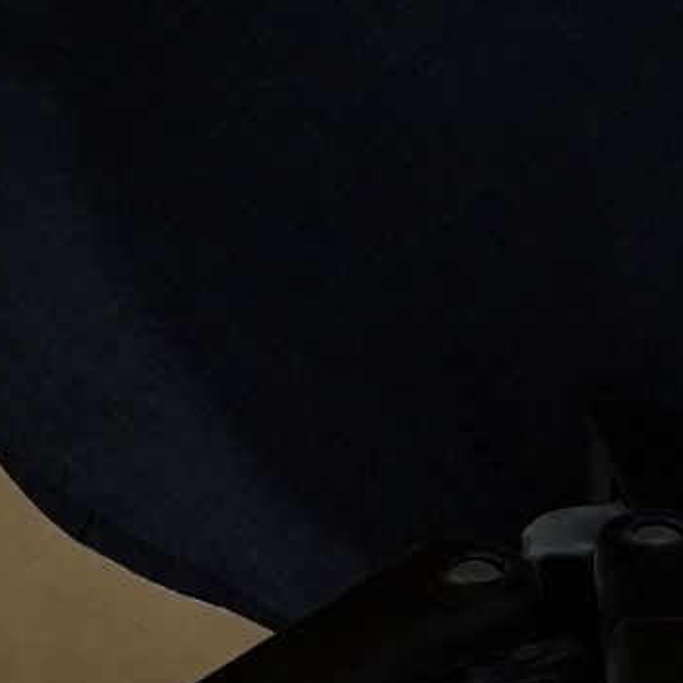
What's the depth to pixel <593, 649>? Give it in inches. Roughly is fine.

5 inches

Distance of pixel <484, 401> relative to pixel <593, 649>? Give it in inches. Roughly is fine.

3 inches

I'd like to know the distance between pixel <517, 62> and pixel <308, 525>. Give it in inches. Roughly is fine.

3 inches

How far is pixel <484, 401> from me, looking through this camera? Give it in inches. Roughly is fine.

8 inches

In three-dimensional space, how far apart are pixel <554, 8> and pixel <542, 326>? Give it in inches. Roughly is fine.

2 inches

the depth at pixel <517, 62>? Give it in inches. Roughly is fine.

7 inches

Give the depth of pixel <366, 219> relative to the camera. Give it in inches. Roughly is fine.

7 inches

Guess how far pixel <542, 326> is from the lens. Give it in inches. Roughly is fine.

7 inches

